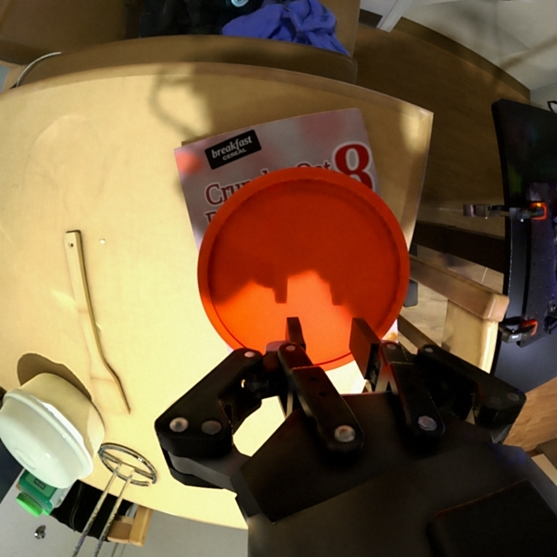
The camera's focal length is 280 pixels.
would 7.7 cm of forward travel leave the gripper short of the wooden spatula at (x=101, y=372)
[A] Yes [B] No
[A] Yes
Distance, please: fingertips to the white lidded container at (x=63, y=402).
[A] 44.4 cm [B] 79.9 cm
[A] 44.4 cm
From the jaws, how far left or right is the wooden spatula?
[A] 30.1 cm to the left [B] 30.1 cm to the right
[A] 30.1 cm to the left
Which way, up or down in its own camera frame, should the end effector shift to point directly at the wooden spatula?
[A] down [B] up
[A] down
What's the sideways correction so the jaws line up with pixel (x=347, y=142)?
[A] 4.1 cm to the right [B] 4.1 cm to the left
[A] 4.1 cm to the right
Would the jaws have to travel up or down in the wrist-cam image to be aimed directly at pixel (x=347, y=142)?
[A] down [B] up
[B] up
Does pixel (x=277, y=205) sit on the left-hand side of the gripper in this picture?
[A] Yes [B] No
[A] Yes
Fingertips to pixel (x=368, y=185): how far?
[A] 16.0 cm [B] 7.4 cm
[A] 16.0 cm
